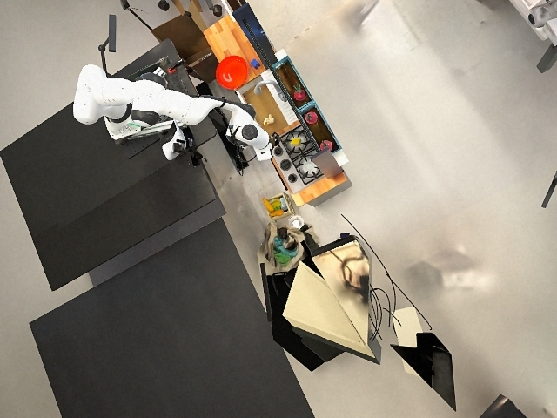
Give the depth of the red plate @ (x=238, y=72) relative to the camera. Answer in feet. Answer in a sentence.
Along the camera's viewing axis, the red plate @ (x=238, y=72) is 7.5 ft out.
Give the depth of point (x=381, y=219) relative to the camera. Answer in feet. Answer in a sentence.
Along the camera's viewing axis, point (x=381, y=219) is 8.6 ft out.
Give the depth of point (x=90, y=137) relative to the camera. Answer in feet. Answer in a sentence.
Along the camera's viewing axis, point (x=90, y=137) is 7.7 ft out.
